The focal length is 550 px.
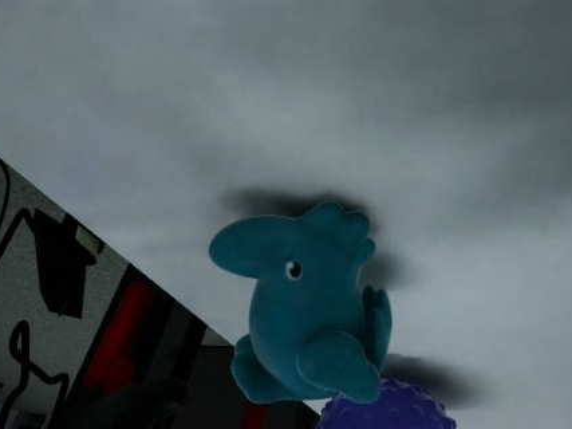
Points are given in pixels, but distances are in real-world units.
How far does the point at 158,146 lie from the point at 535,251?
0.434 ft

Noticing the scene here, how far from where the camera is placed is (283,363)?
0.19 meters

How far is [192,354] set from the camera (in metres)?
0.49

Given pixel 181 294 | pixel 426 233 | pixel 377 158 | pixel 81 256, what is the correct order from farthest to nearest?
1. pixel 81 256
2. pixel 181 294
3. pixel 426 233
4. pixel 377 158

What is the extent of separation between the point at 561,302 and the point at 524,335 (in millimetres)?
35

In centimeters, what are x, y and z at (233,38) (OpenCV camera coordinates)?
(-1.3, -4.5, 14.3)

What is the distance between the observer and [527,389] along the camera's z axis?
0.28 meters

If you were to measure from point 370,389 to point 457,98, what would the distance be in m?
0.11

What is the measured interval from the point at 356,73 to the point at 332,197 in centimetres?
5.6

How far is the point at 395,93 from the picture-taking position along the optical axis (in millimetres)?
144

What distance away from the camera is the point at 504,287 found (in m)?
0.21

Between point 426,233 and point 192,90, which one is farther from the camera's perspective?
point 426,233

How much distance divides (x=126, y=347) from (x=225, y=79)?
269 mm

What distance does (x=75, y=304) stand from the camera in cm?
34.8

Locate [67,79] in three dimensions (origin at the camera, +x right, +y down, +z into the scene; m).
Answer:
(-0.067, -0.041, 0.172)

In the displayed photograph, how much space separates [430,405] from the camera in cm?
28.6

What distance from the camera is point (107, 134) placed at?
7.50 inches

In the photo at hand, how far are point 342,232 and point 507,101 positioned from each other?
0.228 feet

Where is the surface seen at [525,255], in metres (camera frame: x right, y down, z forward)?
(0.082, 0.014, 0.188)

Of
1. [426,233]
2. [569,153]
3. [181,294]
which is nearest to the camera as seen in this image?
[569,153]

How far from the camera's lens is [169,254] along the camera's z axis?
254 mm

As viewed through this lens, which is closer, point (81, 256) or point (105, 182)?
point (105, 182)

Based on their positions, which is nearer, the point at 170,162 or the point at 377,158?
the point at 377,158
